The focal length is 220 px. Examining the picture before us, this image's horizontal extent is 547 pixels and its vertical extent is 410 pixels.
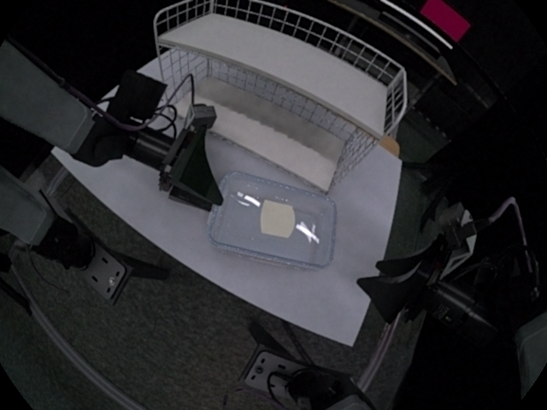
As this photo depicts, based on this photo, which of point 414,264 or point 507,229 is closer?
point 414,264

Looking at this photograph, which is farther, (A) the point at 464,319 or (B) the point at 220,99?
(B) the point at 220,99

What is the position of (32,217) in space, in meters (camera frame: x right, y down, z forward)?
(-0.272, 0.014, 0.135)

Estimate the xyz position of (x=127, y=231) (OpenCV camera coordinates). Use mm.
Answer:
(-688, 127, 864)

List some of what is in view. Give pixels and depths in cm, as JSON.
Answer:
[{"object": "shelf board", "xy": [258, 134], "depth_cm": 43.8}]

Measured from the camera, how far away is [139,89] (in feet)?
0.728

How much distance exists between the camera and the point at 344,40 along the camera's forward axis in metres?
1.302

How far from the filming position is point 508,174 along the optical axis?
0.779m

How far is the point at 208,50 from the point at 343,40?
1627 millimetres

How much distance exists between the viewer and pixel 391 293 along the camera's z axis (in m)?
0.221

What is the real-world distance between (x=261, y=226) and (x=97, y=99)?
5.327 feet

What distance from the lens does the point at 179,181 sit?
0.261 m

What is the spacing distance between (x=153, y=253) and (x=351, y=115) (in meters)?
0.945

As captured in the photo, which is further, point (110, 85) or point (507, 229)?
point (110, 85)

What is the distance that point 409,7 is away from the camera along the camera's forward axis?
1.796 feet

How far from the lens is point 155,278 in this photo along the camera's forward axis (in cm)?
69.9

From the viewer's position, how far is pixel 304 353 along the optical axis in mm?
833

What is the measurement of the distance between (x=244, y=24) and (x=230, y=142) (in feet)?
0.811
